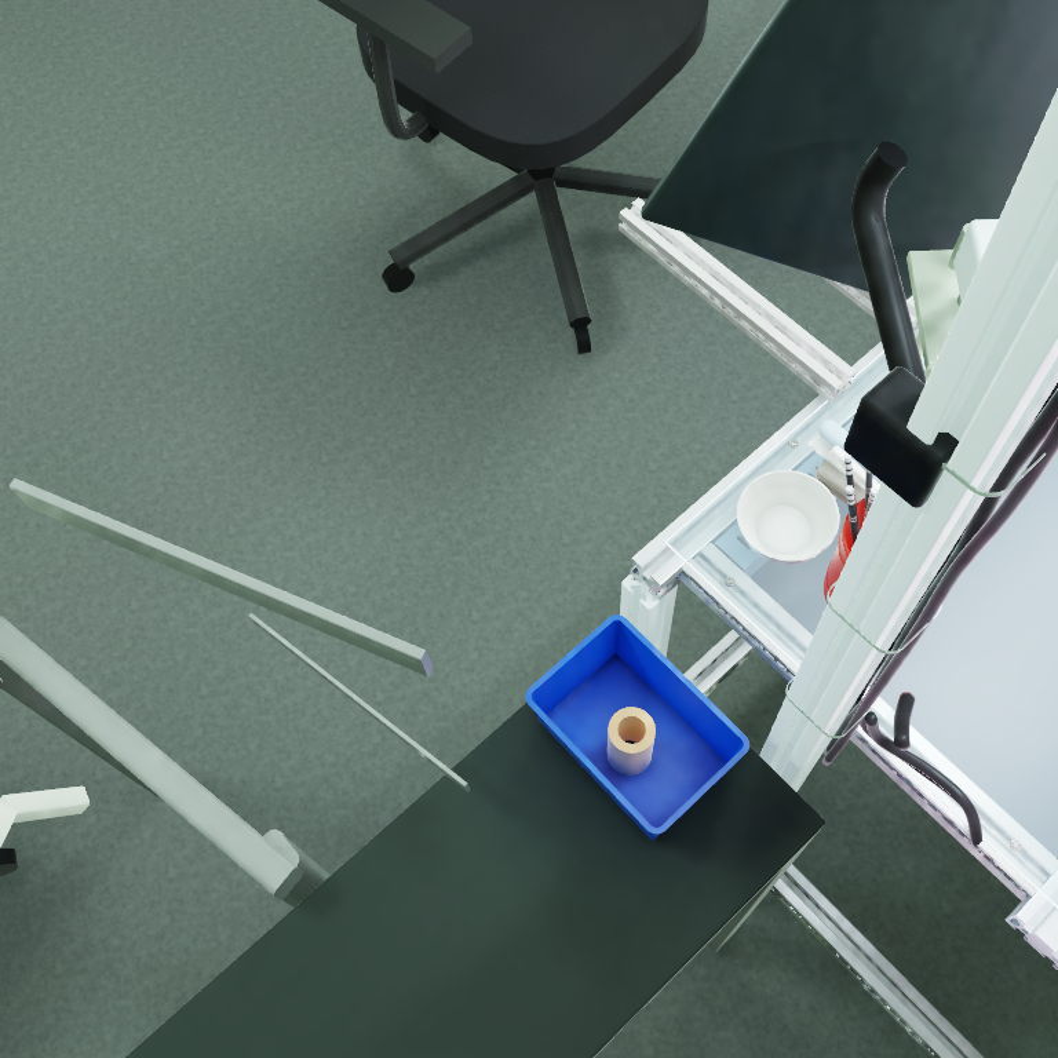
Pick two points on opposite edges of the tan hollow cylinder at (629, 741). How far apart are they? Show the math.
True size ≈ 3.9 cm
Edge pixels: (607, 741), (654, 741)
Size in pixels = 654 - 607 = 47 px
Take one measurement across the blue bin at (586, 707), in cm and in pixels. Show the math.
True size ≈ 17.3 cm
Edge pixels: (569, 652), (703, 793)
Size in pixels = √((703 - 569)² + (793 - 652)²) = 195 px
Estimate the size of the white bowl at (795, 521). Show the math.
True size ≈ 9.1 cm
Edge pixels: (752, 480), (822, 550)
Size in pixels = √((822 - 752)² + (550 - 480)²) = 99 px
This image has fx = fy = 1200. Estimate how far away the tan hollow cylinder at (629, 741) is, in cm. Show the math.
Depth = focal length · true size / size in pixels = 1200 · 3.9 / 47 = 99.6 cm
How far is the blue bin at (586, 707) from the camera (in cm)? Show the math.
Depth = focal length · true size / size in pixels = 1200 · 17.3 / 195 = 106.5 cm
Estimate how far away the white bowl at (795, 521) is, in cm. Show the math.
Depth = focal length · true size / size in pixels = 1200 · 9.1 / 99 = 110.3 cm
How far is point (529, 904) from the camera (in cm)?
102.7
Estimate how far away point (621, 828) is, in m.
1.05
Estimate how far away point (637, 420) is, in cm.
208.3
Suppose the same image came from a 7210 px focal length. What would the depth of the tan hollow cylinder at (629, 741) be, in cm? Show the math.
Depth = focal length · true size / size in pixels = 7210 · 3.9 / 47 = 598.3 cm
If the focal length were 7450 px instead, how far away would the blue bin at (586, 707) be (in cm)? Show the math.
Depth = focal length · true size / size in pixels = 7450 · 17.3 / 195 = 660.9 cm
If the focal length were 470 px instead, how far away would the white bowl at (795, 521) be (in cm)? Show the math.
Depth = focal length · true size / size in pixels = 470 · 9.1 / 99 = 43.2 cm
